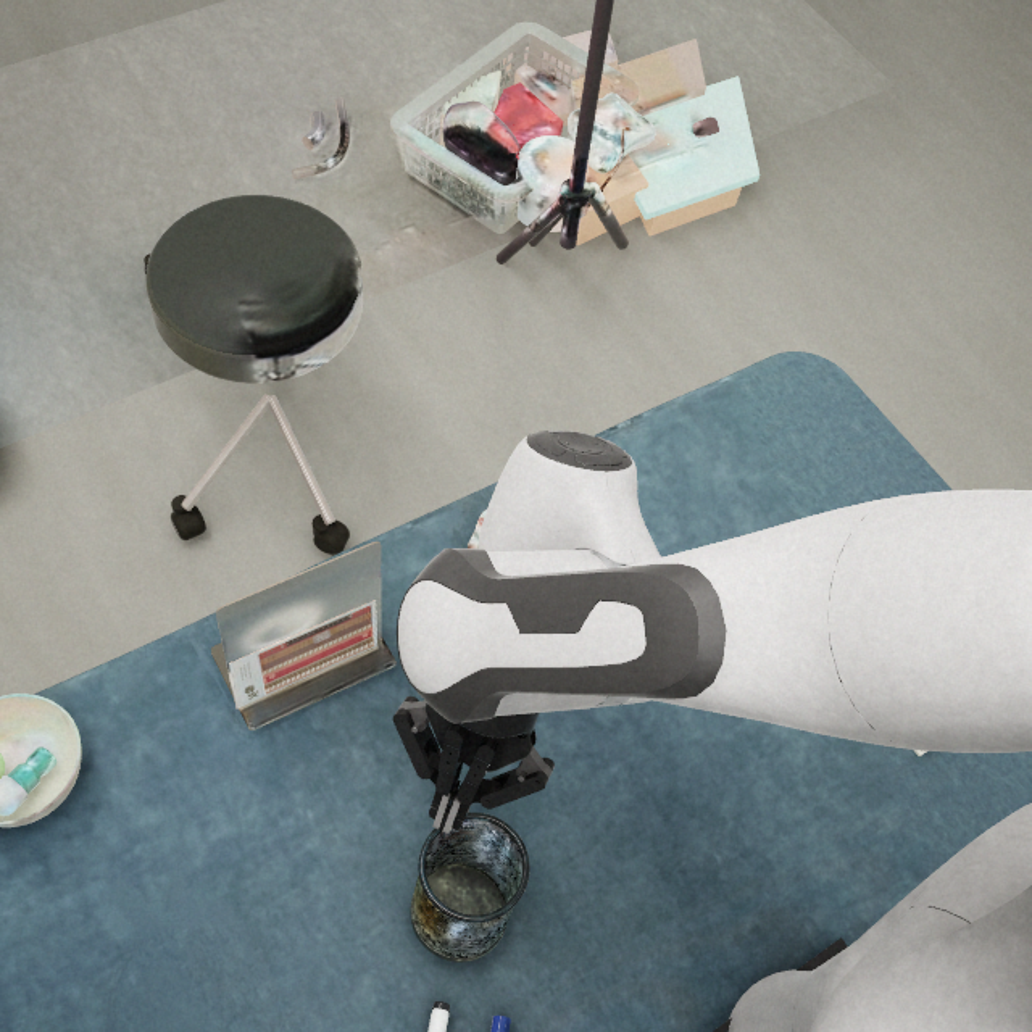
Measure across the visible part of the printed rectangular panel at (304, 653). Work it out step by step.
Actual size ≈ 14.0 cm
Endpoints: (232, 686), (377, 622)
Apparent size = √((377 - 232)² + (686 - 622)²) = 158 px
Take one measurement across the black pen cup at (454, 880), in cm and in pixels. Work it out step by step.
Actual size ≈ 8.0 cm
Endpoints: (419, 863), (512, 909)
Apparent size = √((512 - 419)² + (909 - 863)²) = 104 px
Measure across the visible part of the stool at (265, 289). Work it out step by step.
Actual size ≈ 29.4 cm
Endpoints: (147, 289), (362, 289)
Apparent size = 362 - 147 = 215 px
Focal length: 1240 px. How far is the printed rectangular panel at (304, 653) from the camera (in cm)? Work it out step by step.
Depth = focal length · actual size / apparent size = 1240 · 14.0 / 158 = 109.9 cm
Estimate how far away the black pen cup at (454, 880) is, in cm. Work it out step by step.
Depth = focal length · actual size / apparent size = 1240 · 8.0 / 104 = 95.4 cm
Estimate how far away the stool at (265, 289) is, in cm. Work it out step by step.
Depth = focal length · actual size / apparent size = 1240 · 29.4 / 215 = 169.6 cm
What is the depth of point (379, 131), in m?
2.589
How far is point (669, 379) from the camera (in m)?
2.323
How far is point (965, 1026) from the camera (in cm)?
62.6
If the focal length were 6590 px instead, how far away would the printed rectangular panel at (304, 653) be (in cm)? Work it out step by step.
Depth = focal length · actual size / apparent size = 6590 · 14.0 / 158 = 583.9 cm
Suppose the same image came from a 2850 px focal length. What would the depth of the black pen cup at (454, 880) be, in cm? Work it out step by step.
Depth = focal length · actual size / apparent size = 2850 · 8.0 / 104 = 219.2 cm
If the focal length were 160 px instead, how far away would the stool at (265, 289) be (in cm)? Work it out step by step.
Depth = focal length · actual size / apparent size = 160 · 29.4 / 215 = 21.9 cm
